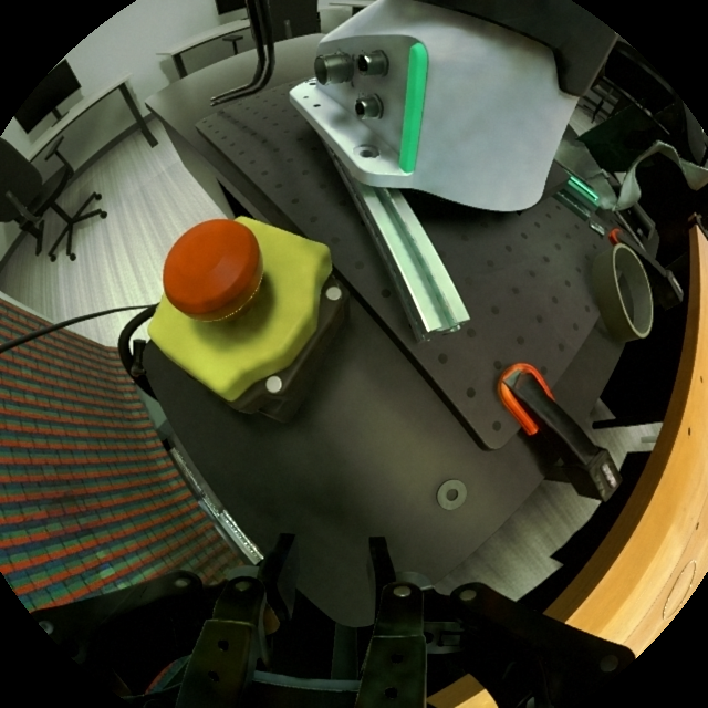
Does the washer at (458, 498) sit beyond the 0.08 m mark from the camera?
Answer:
yep
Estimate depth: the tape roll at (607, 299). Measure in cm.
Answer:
Looks like 15.6 cm.
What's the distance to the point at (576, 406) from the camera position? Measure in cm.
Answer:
The point at (576, 406) sits about 16.1 cm away.
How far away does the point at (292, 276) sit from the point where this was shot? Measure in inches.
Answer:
It's about 4.5 in away.
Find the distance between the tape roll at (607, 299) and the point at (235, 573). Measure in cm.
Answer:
Best guess: 27.6 cm.
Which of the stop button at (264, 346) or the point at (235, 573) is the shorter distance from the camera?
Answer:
The point at (235, 573), I think.
